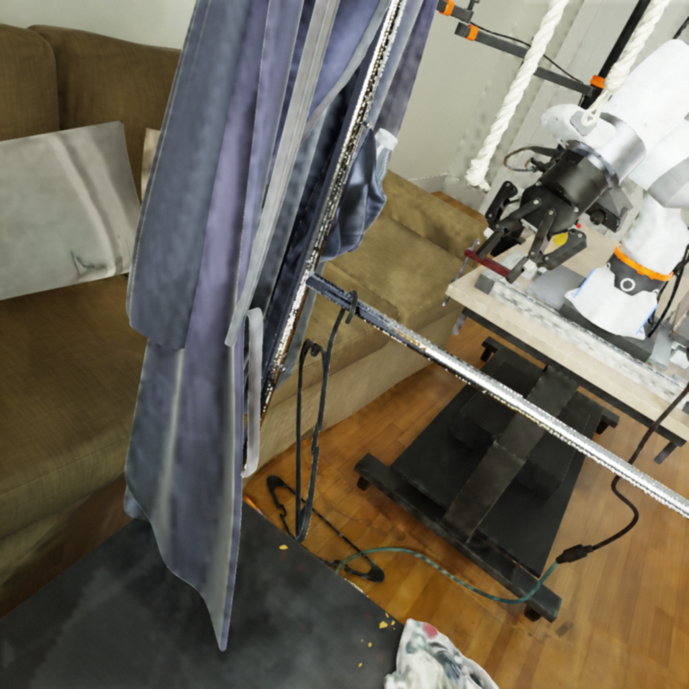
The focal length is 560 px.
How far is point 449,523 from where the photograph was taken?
4.862ft

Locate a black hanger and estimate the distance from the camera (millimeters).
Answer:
(301, 523), 656 millimeters

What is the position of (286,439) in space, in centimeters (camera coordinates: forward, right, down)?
(162.2, -16.9, 27.4)

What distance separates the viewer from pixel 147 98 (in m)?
1.437

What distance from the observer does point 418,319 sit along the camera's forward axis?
5.861 ft

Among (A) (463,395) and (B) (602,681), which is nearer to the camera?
(B) (602,681)

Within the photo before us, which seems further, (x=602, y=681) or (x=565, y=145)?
(x=602, y=681)

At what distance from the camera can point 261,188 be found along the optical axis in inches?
16.02

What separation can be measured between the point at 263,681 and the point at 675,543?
1.801m

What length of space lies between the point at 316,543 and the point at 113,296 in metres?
0.795

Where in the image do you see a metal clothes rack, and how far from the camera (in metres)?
[313,241], 0.689 metres

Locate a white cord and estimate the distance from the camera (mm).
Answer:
(473, 171), 467 mm

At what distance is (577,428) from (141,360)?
1.476 metres

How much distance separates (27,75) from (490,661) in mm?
1704

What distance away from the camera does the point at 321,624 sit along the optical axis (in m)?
0.801

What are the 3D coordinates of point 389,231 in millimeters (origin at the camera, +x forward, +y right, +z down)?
(2143, 174, -432)

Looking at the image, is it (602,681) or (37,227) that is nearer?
(37,227)

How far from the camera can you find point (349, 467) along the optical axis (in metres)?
1.722

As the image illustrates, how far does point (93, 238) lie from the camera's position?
1.213 metres

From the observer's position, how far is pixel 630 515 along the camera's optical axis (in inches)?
78.99
